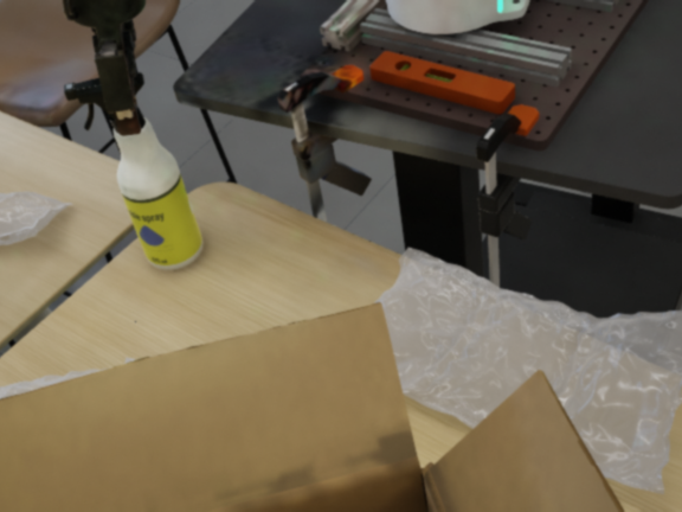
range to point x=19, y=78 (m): 1.92
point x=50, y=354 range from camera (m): 1.04
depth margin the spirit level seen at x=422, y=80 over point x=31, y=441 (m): 0.47
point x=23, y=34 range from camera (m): 2.05
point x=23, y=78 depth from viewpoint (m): 1.92
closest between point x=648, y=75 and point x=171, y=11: point x=648, y=75
